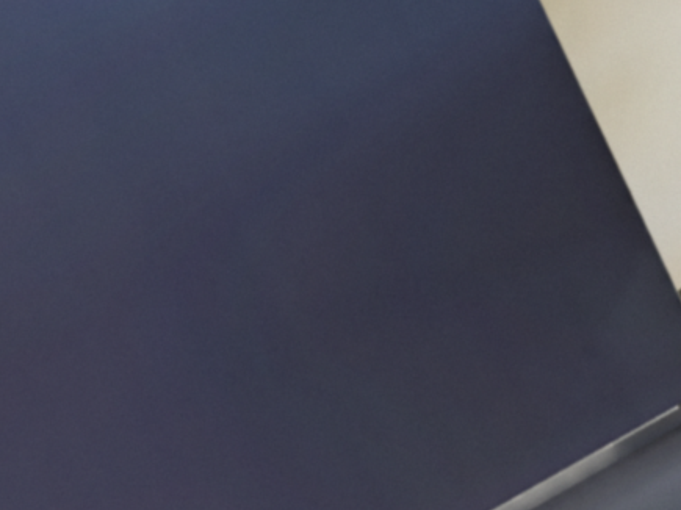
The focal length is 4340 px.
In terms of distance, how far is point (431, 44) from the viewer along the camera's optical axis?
229.3 cm

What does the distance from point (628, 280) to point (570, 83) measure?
0.361 ft

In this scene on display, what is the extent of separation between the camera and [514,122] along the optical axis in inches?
90.87

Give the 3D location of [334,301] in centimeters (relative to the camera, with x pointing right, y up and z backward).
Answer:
(-0.3, -2.4, -226.9)

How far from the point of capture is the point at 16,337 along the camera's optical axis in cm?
220.9

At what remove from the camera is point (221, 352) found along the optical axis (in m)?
2.247

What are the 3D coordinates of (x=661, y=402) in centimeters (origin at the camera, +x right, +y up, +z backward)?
(17.2, -7.9, -233.2)

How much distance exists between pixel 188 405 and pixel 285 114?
0.528 feet

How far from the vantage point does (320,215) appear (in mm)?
2268

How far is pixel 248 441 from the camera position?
2.250m

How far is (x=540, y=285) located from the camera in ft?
7.578

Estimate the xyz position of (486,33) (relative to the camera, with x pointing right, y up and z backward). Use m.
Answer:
(0.077, 0.117, -2.304)

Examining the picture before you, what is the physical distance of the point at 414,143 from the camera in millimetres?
2288

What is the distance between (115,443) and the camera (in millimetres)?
2225
